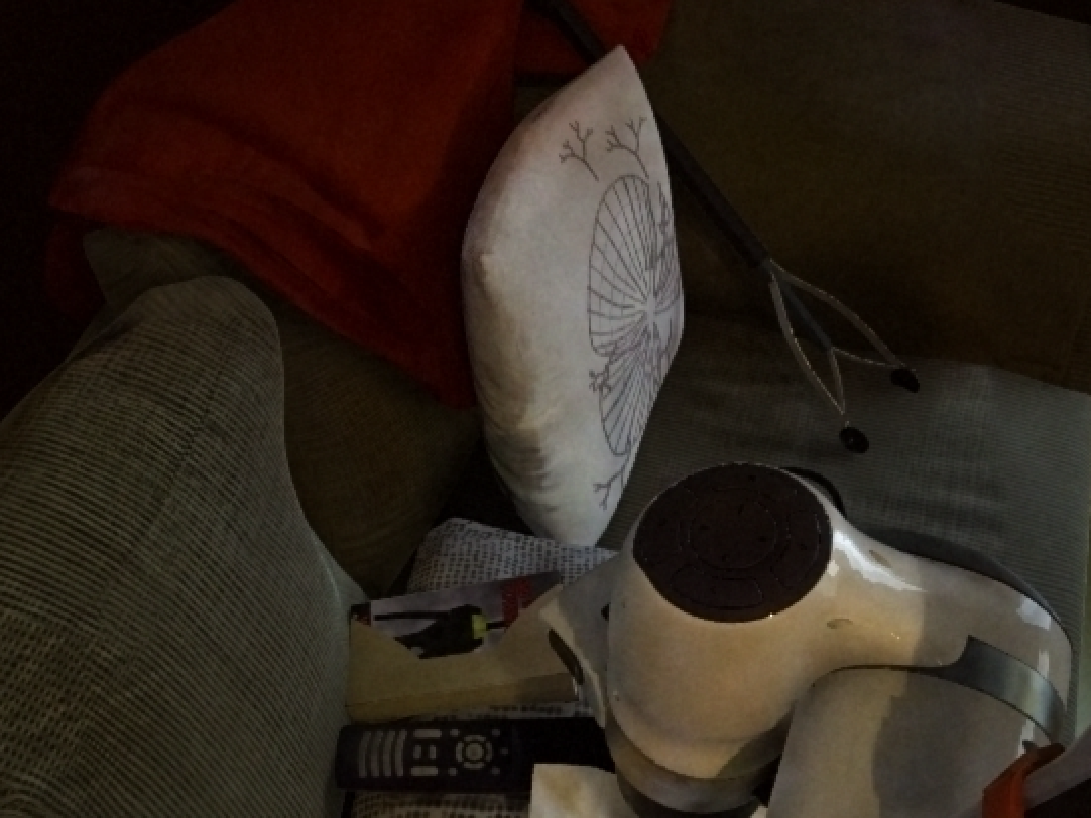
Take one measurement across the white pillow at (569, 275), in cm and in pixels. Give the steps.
True span ≈ 41.1 cm
Edge pixels: (547, 98), (601, 533)
Apparent span = √((601 - 547)² + (533 - 98)²) = 438 px
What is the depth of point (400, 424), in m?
1.154
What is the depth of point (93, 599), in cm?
81.2
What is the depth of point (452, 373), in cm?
115.7
